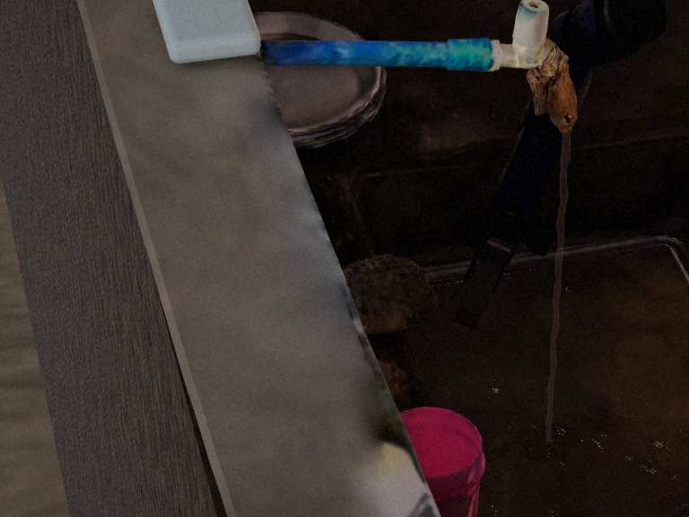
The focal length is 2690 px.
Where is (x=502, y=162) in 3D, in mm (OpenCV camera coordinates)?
(161, -98, 2734)

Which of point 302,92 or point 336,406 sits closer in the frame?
point 336,406

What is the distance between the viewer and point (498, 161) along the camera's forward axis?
2.73m

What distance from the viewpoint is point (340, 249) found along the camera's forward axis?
2.61 metres

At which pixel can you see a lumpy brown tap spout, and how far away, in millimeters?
(549, 54), 2266 millimeters

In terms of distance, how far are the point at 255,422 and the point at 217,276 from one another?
6.59 inches

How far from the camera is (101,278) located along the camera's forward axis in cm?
243.0

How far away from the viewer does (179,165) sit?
6.772 ft

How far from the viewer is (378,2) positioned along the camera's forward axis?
2.96m

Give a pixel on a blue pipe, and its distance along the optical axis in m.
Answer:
[434,53], 2.250 m

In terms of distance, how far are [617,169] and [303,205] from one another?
2.671 ft

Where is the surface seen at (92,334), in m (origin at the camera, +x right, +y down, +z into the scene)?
(-0.246, 0.074, 2.624)

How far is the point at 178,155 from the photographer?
207.5 centimetres

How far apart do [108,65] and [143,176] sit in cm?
15.7

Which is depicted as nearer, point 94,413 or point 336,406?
point 336,406

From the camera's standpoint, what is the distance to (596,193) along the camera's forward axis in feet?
9.12

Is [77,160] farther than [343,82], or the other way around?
[343,82]

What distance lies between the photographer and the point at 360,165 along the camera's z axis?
2721mm

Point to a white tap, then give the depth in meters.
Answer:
(537, 17), 2.236 meters

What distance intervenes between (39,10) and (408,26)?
16.42 inches
